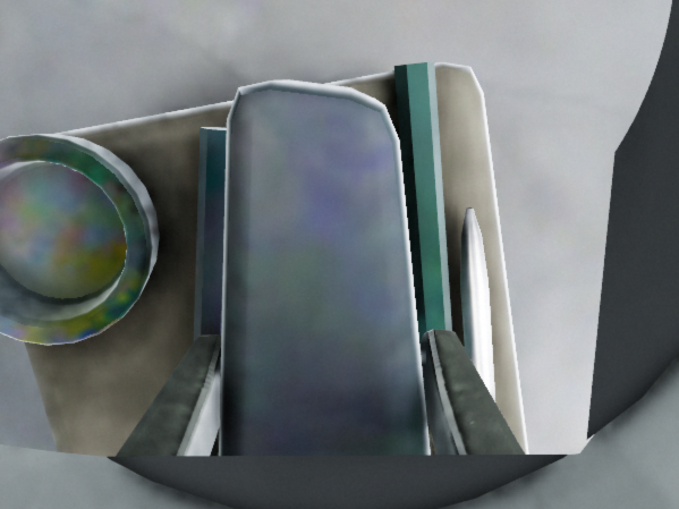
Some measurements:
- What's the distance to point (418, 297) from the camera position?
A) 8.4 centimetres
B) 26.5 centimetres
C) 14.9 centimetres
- C
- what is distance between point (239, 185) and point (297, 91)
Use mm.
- 15 millimetres
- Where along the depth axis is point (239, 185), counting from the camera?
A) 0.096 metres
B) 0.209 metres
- A
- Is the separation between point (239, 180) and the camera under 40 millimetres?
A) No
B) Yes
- A
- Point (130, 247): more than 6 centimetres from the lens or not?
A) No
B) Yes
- B
